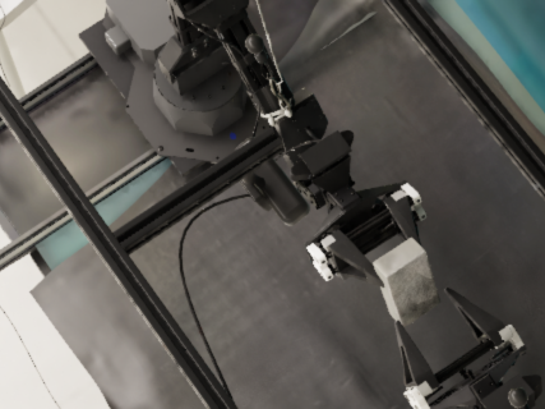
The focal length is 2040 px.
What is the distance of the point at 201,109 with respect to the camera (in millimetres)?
2758

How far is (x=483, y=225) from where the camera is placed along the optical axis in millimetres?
2783

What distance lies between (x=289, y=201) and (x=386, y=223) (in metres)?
0.614

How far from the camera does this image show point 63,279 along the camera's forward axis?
2780 mm

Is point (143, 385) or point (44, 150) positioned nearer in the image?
point (44, 150)

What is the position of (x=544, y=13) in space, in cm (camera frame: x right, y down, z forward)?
(36.0, -25.2, 269.9)

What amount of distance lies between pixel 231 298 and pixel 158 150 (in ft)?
0.766

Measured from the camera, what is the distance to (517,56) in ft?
9.307

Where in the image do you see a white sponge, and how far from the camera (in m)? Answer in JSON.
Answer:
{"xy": [406, 263], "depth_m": 2.396}

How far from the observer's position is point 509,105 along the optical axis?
9.351ft

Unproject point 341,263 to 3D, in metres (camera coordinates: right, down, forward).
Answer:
(0.083, 0.072, 2.468)

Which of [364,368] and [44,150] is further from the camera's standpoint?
[364,368]

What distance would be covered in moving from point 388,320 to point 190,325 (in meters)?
0.266

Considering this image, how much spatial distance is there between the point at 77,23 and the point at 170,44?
1.114m

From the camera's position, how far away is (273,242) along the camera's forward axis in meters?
2.790

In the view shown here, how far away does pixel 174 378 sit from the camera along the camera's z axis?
2719mm

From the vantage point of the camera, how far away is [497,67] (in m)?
2.878
